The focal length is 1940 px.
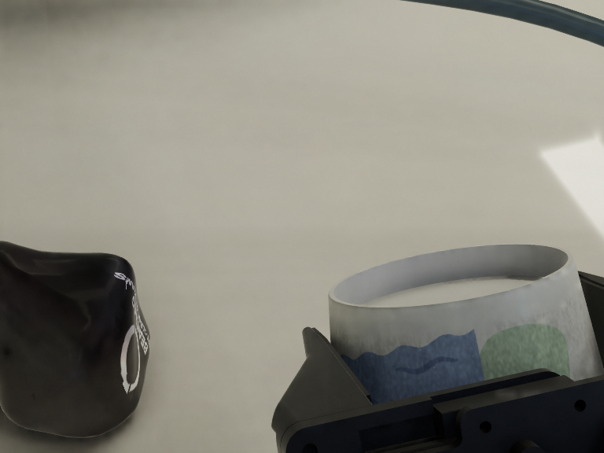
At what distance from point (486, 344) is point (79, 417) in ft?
0.68

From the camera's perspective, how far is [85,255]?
2.035ft

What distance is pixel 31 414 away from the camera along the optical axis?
612 millimetres

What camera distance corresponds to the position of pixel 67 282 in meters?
0.61

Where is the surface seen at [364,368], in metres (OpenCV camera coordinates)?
(0.014, 0.033, 0.449)

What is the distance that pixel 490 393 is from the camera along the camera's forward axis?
1.297ft

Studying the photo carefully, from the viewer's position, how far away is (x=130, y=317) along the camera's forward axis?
2.016 ft

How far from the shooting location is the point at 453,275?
19.46 inches

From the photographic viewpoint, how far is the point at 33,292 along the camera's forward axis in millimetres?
604

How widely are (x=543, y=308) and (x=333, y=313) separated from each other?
5.1 centimetres

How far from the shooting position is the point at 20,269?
23.95 inches

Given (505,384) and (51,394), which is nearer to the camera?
(505,384)

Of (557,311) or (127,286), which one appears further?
(127,286)

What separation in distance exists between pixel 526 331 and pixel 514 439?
5.8 cm

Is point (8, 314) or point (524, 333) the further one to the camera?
point (8, 314)

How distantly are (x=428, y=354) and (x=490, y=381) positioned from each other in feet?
0.14

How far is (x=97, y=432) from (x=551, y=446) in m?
0.26

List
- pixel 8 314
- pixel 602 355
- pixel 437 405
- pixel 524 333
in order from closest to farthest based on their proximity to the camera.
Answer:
pixel 437 405 → pixel 524 333 → pixel 602 355 → pixel 8 314

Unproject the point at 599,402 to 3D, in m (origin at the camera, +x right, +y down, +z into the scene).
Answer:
(0.060, 0.035, 0.388)

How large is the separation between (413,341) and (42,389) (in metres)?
0.20

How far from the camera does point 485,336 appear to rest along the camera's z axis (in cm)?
43.7

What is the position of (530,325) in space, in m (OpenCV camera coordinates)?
(0.052, 0.022, 0.440)

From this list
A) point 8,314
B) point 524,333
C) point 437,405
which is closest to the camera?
point 437,405
